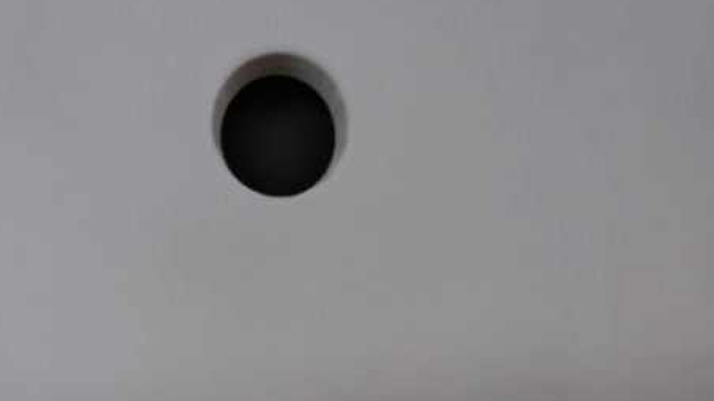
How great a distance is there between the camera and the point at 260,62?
0.122 metres

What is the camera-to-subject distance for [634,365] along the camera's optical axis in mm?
127

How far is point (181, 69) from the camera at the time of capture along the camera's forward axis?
0.396ft

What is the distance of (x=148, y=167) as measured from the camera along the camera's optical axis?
4.80 inches

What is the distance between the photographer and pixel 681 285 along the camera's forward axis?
12.6cm

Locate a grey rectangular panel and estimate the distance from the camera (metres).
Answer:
(85,132), 0.121 metres

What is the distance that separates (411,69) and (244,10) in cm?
2.5

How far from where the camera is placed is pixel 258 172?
0.441 feet

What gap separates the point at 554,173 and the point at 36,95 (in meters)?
0.075

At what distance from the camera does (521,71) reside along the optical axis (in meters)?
0.122

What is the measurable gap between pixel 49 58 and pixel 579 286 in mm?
83

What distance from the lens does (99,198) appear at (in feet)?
0.401

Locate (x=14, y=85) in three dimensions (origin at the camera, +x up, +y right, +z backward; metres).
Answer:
(0.016, -0.049, -0.120)

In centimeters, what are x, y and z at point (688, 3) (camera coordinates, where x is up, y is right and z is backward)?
(2.8, 4.7, -12.2)
